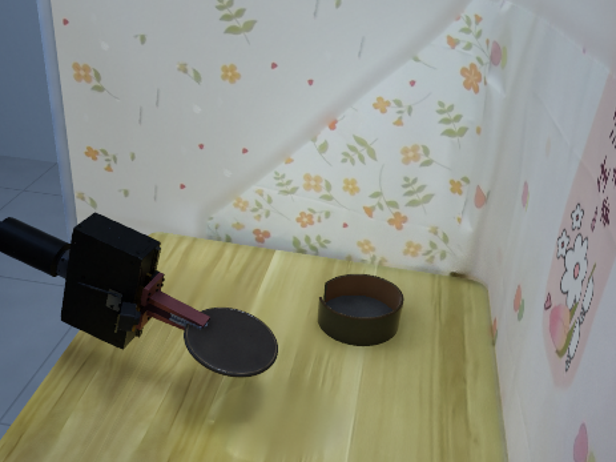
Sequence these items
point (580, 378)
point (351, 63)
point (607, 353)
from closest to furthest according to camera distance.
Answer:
1. point (607, 353)
2. point (580, 378)
3. point (351, 63)

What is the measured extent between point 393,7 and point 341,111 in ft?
0.550

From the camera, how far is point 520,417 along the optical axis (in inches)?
28.76

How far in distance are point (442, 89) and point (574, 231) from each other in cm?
38.5

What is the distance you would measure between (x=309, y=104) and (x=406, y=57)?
16.1 cm

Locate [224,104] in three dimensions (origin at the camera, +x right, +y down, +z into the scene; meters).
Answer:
(-0.130, -0.196, 1.026)

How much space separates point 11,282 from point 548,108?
1.975 m

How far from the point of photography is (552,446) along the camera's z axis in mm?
583

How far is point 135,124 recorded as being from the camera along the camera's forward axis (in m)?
1.074

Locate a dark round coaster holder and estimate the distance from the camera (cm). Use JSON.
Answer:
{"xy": [371, 302], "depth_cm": 99.8}

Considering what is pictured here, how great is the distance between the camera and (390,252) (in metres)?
1.084

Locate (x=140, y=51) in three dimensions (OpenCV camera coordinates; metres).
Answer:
(-0.256, -0.274, 1.011)

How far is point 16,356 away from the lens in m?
1.919

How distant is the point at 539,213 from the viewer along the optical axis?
0.753 meters

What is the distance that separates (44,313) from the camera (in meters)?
2.096

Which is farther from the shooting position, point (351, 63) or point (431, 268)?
point (431, 268)

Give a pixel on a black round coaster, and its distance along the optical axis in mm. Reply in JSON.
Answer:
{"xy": [241, 352], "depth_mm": 751}

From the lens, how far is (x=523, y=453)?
0.702 metres

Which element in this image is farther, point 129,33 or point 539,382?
point 129,33
